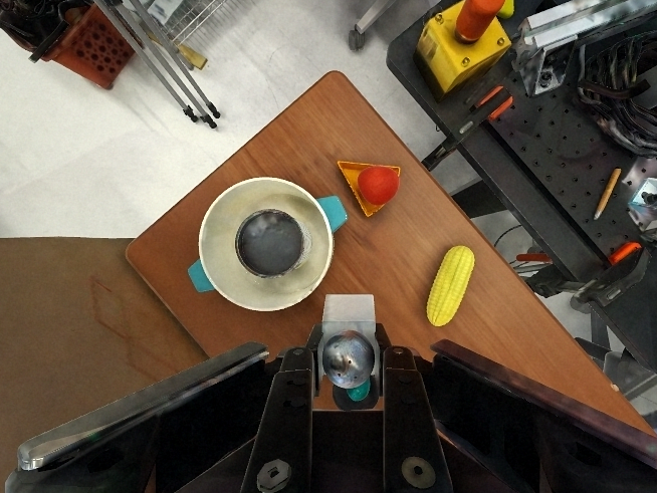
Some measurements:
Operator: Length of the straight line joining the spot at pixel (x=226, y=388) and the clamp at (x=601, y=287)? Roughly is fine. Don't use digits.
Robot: forty centimetres
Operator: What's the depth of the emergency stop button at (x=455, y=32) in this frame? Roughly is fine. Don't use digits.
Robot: twenty-five centimetres
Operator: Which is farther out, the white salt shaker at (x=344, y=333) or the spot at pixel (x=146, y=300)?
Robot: the spot at pixel (x=146, y=300)
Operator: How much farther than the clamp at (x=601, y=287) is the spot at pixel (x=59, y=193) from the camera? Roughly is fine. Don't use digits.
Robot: ninety-two centimetres
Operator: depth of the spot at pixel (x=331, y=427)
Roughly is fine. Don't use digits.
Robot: six centimetres
